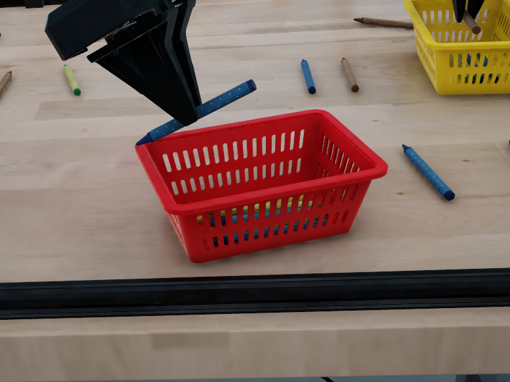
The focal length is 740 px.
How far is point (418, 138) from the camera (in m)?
0.670
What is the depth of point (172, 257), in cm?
53.6
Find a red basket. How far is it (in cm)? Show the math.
Location: (198, 248)
Edge pixels: (161, 203), (380, 158)
Apparent span = √((380 - 161)² + (203 - 158)²) = 224 px
Real span ≈ 16.0 cm
Distance = focal length · real span / apparent span = 740 · 16.0 / 224 = 52.9 cm
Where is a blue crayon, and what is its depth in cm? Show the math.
Location: (228, 95)
Edge pixels: (197, 113), (255, 83)
Apparent span = √((255 - 197)² + (113 - 83)²) = 65 px
Real span ≈ 4.2 cm
Distance = focal length · real span / apparent span = 740 · 4.2 / 65 = 47.8 cm
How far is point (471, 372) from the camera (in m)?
0.474
